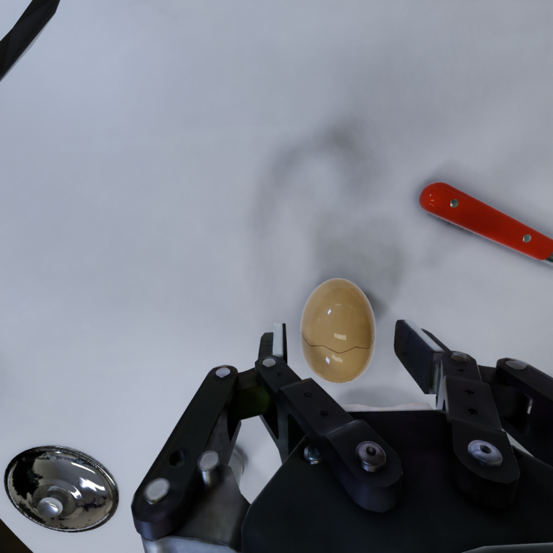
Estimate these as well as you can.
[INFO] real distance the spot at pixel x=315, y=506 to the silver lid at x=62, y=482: 0.268 m
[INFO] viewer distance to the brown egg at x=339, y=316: 0.153 m
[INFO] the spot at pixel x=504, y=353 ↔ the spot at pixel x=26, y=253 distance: 0.331 m
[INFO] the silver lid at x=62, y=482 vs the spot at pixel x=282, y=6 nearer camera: the spot at pixel x=282, y=6
